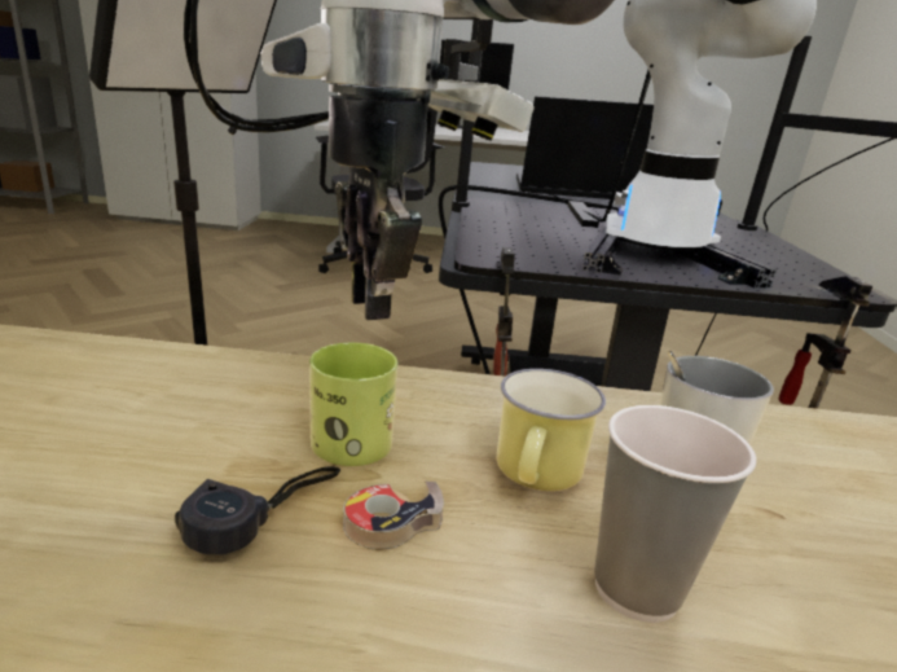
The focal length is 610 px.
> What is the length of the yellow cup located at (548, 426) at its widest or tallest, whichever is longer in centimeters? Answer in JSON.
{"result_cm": 12.1}
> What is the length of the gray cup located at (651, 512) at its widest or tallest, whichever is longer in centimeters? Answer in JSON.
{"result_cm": 15.1}
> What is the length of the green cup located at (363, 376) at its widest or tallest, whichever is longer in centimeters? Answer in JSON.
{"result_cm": 12.5}
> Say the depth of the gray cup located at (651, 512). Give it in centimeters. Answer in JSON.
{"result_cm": 39.6}
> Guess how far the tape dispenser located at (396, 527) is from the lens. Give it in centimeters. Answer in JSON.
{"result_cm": 49.2}
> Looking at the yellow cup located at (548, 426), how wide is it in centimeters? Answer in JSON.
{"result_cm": 8.4}
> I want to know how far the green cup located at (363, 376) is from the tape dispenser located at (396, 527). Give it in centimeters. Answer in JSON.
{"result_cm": 19.5}
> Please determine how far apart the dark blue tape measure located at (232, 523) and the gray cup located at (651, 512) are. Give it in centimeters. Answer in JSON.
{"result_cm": 29.7}
